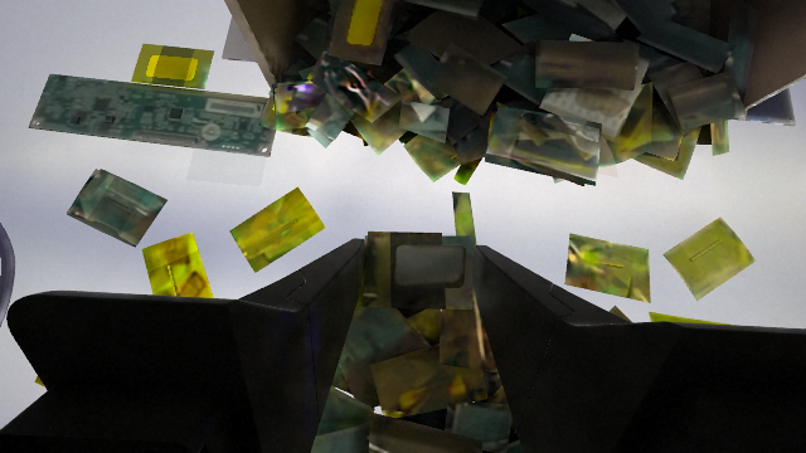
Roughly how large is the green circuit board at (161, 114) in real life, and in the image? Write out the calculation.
Physical size ≈ 12.8 cm
Edge pixels: (39, 99), (266, 127)
Size in the image = √((266 − 39)² + (127 − 99)²) = 229 px
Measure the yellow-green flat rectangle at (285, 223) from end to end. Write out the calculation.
Physical size ≈ 4.2 cm
Edge pixels: (241, 252), (312, 206)
Size in the image = √((312 − 241)² + (252 − 206)²) = 85 px
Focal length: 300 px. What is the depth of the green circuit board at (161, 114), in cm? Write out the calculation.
Depth = focal length × physical size / size in the image = 300 × 12.8 / 229 = 16.8 cm
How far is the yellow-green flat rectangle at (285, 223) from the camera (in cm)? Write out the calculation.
Depth = focal length × physical size / size in the image = 300 × 4.2 / 85 = 14.8 cm
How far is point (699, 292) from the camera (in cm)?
15.1
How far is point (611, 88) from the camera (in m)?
0.13
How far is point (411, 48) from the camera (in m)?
0.15
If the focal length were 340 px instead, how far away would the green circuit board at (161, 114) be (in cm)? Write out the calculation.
Depth = focal length × physical size / size in the image = 340 × 12.8 / 229 = 19.0 cm
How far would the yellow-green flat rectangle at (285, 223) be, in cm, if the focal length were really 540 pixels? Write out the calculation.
Depth = focal length × physical size / size in the image = 540 × 4.2 / 85 = 26.7 cm
